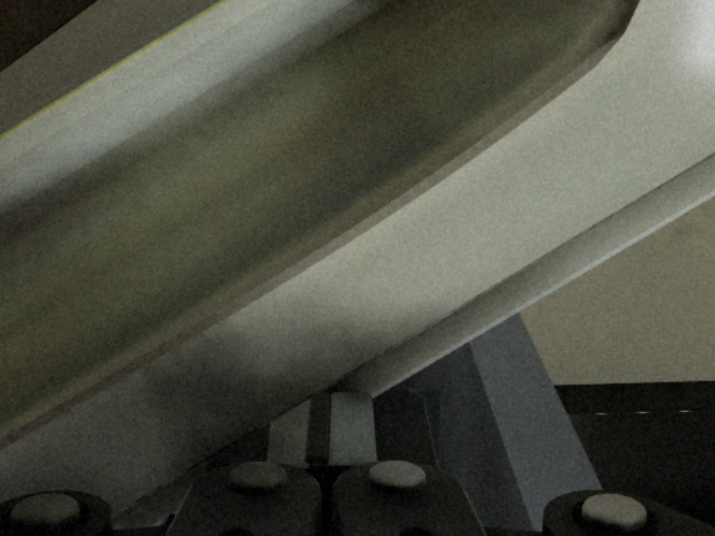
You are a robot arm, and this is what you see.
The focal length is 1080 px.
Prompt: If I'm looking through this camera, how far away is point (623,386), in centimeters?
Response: 105.1 cm

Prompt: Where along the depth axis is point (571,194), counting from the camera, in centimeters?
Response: 10.4 cm

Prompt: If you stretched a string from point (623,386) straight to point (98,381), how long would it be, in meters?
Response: 0.989 m

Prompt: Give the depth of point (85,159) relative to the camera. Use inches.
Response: 5.2 in

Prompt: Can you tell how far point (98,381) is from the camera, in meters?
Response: 0.109 m

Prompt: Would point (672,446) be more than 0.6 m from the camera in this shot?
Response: yes

